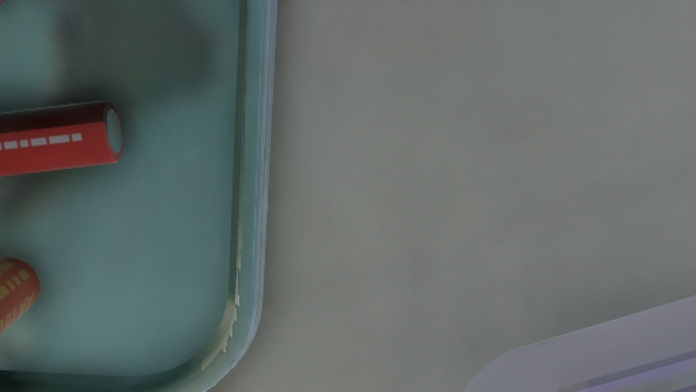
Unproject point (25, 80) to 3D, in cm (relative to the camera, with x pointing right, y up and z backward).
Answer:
(-7.1, 2.5, -17.2)

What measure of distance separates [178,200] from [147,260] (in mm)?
16

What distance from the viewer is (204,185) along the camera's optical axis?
177 millimetres

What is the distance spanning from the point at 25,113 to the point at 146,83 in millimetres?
26

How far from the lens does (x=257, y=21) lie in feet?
0.535

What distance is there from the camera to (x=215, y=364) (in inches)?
7.07

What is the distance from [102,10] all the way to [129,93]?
0.018 m

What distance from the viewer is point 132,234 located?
0.589ft

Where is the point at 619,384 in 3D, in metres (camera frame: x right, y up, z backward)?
(0.047, -0.033, -0.135)

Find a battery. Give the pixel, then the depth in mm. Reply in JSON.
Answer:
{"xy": [70, 149], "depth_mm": 162}

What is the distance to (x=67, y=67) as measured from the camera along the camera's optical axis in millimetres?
171

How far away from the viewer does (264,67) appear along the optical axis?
0.545 ft

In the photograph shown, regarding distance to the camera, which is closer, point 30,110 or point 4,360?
point 30,110

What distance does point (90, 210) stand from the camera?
0.178 m

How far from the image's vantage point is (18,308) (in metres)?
0.169
